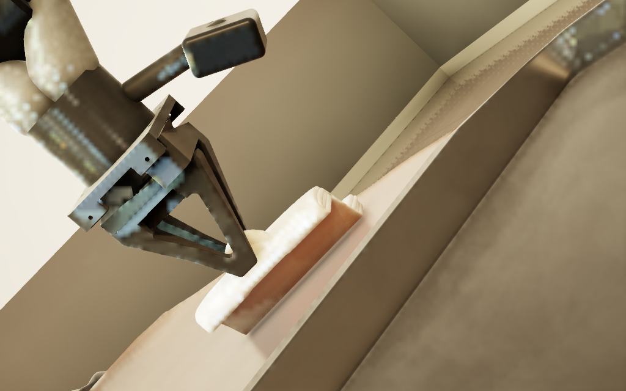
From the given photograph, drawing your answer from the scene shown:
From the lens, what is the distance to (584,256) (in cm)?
25.6

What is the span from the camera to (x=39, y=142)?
1.800ft

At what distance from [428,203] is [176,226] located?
9.14 inches

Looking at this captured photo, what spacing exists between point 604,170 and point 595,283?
0.068 m

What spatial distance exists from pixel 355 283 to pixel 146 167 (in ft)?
0.594

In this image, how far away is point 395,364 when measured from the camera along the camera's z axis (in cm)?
32.1

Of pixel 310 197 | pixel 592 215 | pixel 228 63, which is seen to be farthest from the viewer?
pixel 310 197

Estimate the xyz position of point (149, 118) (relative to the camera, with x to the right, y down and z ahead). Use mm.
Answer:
(-91, -43, 556)

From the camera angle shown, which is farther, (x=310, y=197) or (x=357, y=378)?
(x=310, y=197)

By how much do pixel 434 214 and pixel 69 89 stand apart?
0.772 ft

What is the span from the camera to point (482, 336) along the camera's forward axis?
273 millimetres

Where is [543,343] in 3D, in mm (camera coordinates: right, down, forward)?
(55, 35, 236)

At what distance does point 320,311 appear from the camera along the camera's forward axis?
0.373 m

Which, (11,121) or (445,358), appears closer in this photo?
(445,358)

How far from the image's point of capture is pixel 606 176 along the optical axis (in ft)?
0.955

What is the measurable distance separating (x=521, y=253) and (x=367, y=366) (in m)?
0.076

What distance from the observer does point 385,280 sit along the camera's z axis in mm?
378

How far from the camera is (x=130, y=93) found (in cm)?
55.2

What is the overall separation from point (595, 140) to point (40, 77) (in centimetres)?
32.3

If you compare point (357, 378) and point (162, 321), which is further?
point (162, 321)

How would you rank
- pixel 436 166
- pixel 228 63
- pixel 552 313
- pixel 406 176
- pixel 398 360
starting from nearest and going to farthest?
1. pixel 552 313
2. pixel 398 360
3. pixel 436 166
4. pixel 228 63
5. pixel 406 176

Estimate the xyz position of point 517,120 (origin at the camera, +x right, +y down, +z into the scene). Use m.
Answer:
(0.086, -0.031, 0.418)

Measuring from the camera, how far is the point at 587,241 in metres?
0.263
